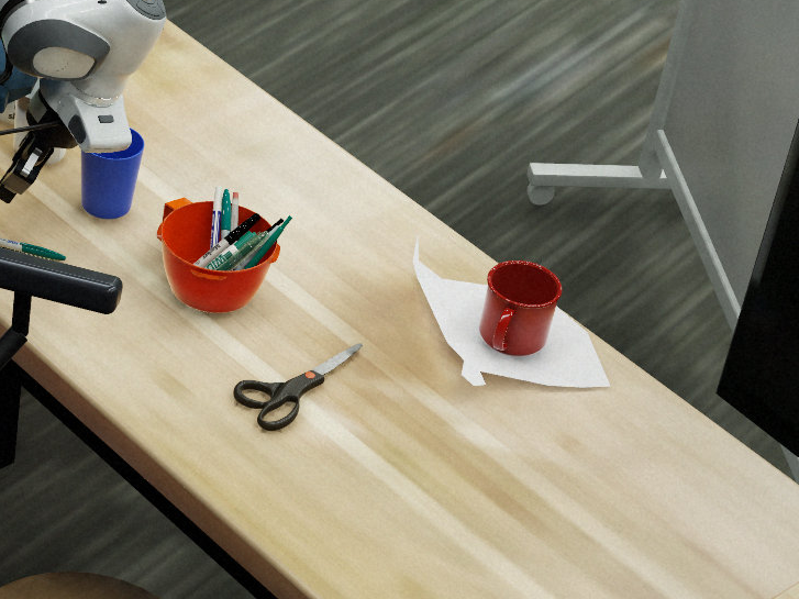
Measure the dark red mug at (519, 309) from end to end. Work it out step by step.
True span ~ 11.4 cm
Edge pixels: (512, 355), (528, 261)
Span in the image = sqrt((528 - 512)**2 + (355 - 261)**2) = 95 px
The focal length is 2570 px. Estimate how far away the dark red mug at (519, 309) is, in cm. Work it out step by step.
Distance from the camera = focal length * true span / span in the image = 2570 * 11.4 / 95 = 308.4 cm
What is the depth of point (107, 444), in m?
2.87
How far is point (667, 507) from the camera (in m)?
2.83
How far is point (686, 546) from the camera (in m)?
2.78
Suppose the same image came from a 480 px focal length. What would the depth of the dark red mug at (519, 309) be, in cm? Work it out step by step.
Distance from the camera = focal length * true span / span in the image = 480 * 11.4 / 95 = 57.6 cm
